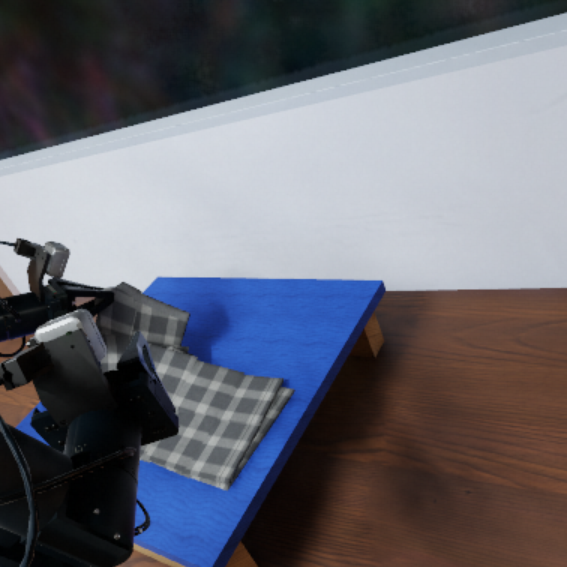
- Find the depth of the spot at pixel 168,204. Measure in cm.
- about 117.3 centimetres
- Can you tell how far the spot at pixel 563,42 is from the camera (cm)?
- about 73.3 centimetres
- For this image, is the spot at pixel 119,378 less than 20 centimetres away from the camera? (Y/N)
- N
